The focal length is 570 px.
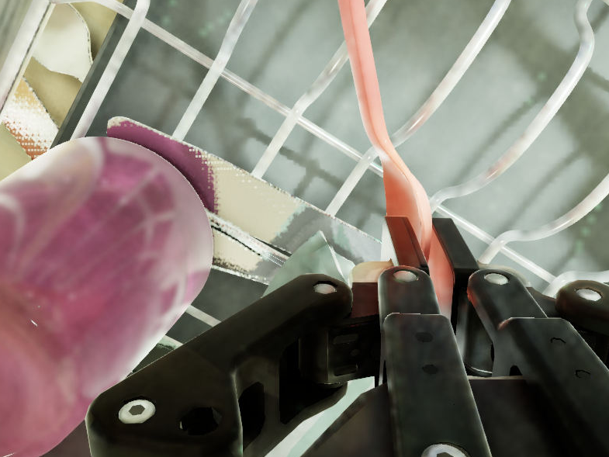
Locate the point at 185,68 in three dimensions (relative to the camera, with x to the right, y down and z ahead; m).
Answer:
(-0.048, -0.064, 0.227)

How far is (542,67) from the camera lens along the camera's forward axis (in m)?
0.23

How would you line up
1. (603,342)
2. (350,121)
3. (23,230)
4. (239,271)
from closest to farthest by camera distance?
(603,342)
(23,230)
(239,271)
(350,121)

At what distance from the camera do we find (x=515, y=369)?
0.10m

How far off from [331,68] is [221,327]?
0.301ft

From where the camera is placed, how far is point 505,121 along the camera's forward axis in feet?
0.77

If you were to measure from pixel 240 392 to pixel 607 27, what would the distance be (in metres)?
0.21

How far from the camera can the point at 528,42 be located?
223 millimetres

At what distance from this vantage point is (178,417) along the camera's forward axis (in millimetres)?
85

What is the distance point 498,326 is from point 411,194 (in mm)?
67

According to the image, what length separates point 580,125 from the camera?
0.769ft

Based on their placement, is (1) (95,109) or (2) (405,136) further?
(1) (95,109)

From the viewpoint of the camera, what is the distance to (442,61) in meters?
0.23

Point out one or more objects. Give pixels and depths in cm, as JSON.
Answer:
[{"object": "knife", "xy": [250, 255], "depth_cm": 21.1}]

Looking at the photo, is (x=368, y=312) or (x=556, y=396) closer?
(x=556, y=396)

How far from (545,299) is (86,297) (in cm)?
10.8

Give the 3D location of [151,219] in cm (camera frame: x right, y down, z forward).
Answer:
(-4.6, -0.3, 17.3)

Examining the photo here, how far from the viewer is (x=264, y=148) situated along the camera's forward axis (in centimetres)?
23.9
